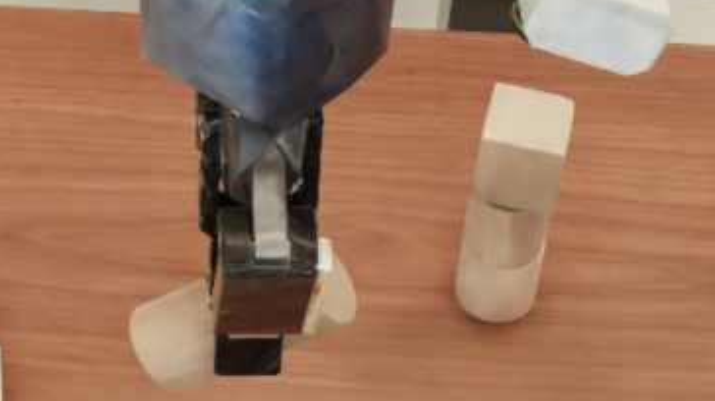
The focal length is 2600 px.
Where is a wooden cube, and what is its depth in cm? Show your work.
Location: (499, 175)
Endpoints: (510, 208), (535, 90)
Apparent size = √((535 − 510)² + (208 − 90)²) = 121 px
Actual size ≈ 4.1 cm
Distance from the camera = focal length × actual size ÷ apparent size = 2600 × 4.1 ÷ 121 = 88.1 cm
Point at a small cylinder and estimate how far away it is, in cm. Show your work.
Location: (507, 287)
Endpoints: (456, 282), (538, 282)
Apparent size = 538 − 456 = 82 px
Actual size ≈ 2.9 cm
Distance from the camera = focal length × actual size ÷ apparent size = 2600 × 2.9 ÷ 82 = 92.0 cm
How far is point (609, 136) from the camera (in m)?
1.000
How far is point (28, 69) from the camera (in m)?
1.017
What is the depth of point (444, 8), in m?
1.291
